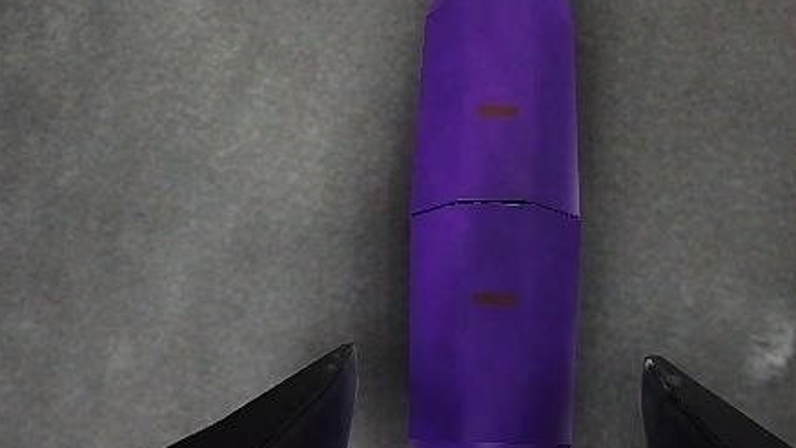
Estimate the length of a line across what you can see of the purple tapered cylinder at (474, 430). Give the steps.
Real span ≈ 3.1 cm
Edge pixels: (408, 430), (571, 431)
Span in the image = √((571 − 408)² + (431 − 430)²) = 163 px
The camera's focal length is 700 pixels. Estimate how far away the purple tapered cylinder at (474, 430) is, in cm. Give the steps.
Depth = focal length × real span / span in the image = 700 × 3.1 / 163 = 13.3 cm
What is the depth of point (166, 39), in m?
0.173
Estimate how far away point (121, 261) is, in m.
0.165
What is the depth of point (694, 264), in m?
0.162
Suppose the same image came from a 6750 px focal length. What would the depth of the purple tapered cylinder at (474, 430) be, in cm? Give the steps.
Depth = focal length × real span / span in the image = 6750 × 3.1 / 163 = 128.4 cm
